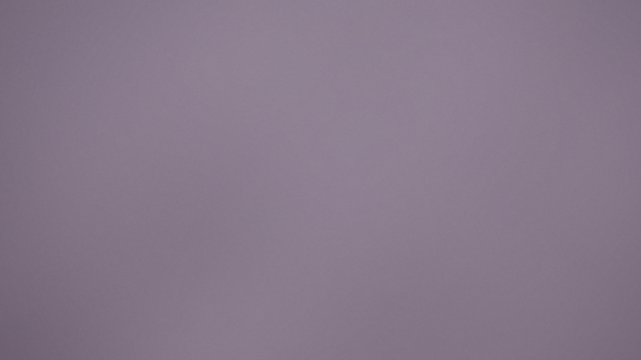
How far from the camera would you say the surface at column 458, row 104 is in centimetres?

116.1

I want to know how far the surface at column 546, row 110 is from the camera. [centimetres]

116.8

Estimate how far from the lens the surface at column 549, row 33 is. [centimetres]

114.2

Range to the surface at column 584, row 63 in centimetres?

115.4

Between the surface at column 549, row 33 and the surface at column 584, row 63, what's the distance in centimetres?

2.8

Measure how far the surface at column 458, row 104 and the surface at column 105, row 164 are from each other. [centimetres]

19.6

